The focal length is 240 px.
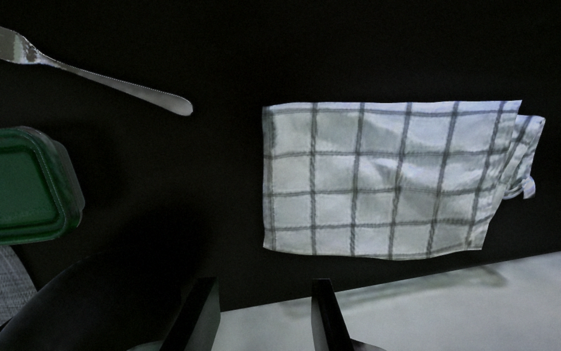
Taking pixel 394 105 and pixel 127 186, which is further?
pixel 127 186

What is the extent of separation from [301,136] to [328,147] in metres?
0.026

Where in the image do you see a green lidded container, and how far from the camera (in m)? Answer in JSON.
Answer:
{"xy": [66, 161], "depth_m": 0.193}

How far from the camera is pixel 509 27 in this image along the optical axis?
181 millimetres

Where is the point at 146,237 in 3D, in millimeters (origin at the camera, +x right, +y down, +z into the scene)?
(-131, 61, 229)

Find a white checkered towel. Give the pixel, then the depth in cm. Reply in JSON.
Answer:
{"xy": [321, 176], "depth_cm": 20.9}

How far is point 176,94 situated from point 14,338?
179 millimetres

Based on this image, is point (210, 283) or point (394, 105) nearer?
point (210, 283)

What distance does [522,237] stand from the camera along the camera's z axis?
24.1cm

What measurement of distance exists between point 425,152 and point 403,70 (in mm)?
71

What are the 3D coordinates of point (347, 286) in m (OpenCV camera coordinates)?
(0.072, 0.119, 0.254)

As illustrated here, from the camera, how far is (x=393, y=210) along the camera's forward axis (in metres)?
0.220

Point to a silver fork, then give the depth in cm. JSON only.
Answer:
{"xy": [13, 50], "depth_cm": 17.5}

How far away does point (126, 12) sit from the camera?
0.171m

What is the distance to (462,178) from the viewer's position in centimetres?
20.9

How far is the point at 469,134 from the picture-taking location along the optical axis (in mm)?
198

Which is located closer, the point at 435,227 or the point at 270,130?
the point at 270,130

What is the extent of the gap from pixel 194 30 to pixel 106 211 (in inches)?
6.99

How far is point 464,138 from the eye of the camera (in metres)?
0.199

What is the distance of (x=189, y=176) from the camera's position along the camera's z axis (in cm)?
21.1
